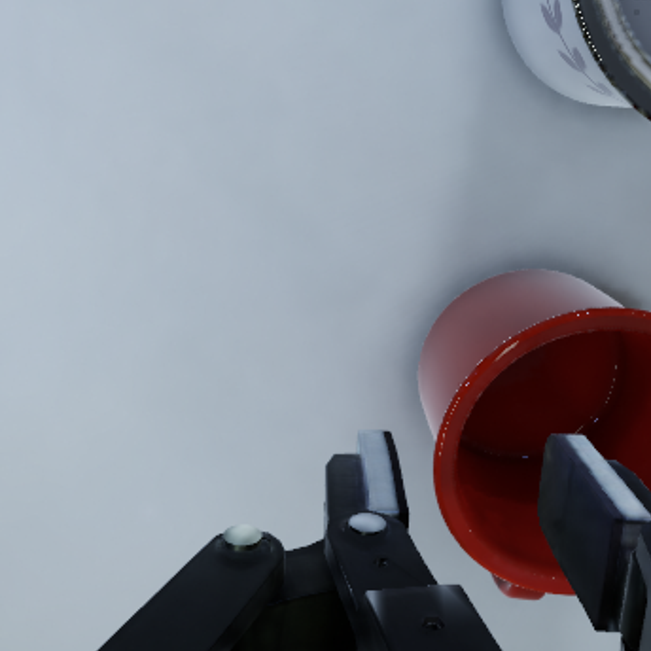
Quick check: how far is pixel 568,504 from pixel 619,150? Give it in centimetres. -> About 17.6 centimetres apart.
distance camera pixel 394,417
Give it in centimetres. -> Its depth is about 31.1 centimetres.
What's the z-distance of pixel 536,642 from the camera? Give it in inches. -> Estimated at 13.5 inches.
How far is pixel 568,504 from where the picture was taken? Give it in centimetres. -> Roughly 14.7 centimetres from the viewpoint.
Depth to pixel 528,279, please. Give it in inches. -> Roughly 10.8 inches from the viewpoint.
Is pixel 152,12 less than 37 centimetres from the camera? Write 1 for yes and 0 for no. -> 1
